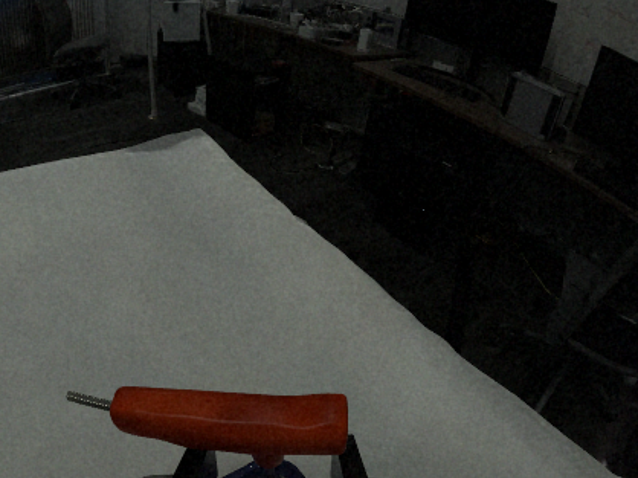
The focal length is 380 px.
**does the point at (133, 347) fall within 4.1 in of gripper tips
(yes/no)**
No

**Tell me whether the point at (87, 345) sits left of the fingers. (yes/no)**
Yes

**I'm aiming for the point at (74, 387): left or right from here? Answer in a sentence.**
Compared with the jaws, the point at (74, 387) is off to the left.

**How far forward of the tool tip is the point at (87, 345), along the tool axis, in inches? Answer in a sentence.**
Measured along the approach axis, the fingertips are short of the point at (87, 345) by 5.4 in.

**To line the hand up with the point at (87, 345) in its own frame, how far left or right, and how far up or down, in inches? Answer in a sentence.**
The sideways and vertical offset from the gripper's axis to the point at (87, 345) is 6.0 in left and 0.7 in down.

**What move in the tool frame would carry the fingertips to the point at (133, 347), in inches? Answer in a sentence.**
In the gripper frame, the offset from the fingertips to the point at (133, 347) is 4.5 in left, 0.6 in down and 5.7 in forward.

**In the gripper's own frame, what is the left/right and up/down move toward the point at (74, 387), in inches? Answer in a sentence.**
The in-plane displacement from the gripper axis to the point at (74, 387) amounts to 6.0 in left and 1.6 in down.

